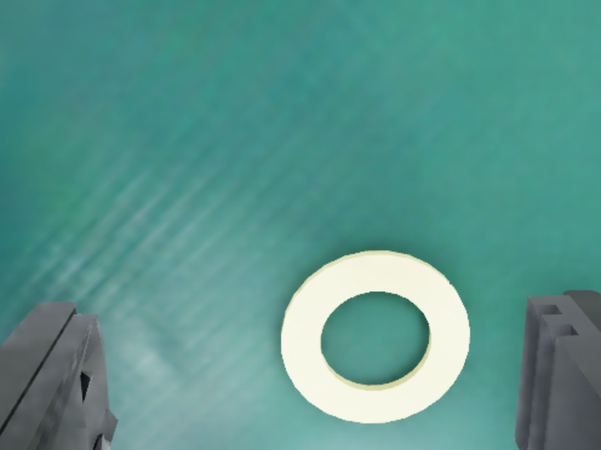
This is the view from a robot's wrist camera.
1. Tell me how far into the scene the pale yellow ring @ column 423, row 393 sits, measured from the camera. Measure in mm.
96 millimeters
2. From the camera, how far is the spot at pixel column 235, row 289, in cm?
9.3 centimeters
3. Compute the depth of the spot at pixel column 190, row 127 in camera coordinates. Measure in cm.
8.6 centimeters
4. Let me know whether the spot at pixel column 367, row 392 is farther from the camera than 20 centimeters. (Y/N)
N
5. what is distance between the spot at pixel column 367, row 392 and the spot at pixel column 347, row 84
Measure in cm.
3.9 centimeters
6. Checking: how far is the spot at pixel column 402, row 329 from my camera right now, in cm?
9.5 centimeters
